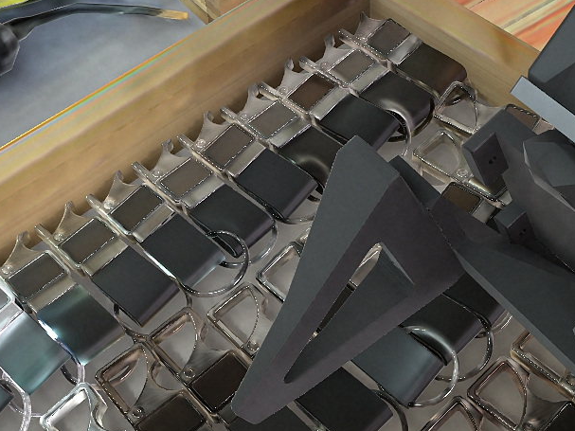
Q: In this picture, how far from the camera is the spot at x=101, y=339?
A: 33.9 cm.
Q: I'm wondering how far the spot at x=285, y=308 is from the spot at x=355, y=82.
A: 20.3 cm.
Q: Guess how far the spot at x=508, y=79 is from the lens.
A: 39.8 cm.
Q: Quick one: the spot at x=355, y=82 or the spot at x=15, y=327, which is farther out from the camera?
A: The spot at x=355, y=82.
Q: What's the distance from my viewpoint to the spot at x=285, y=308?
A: 23.4 cm.
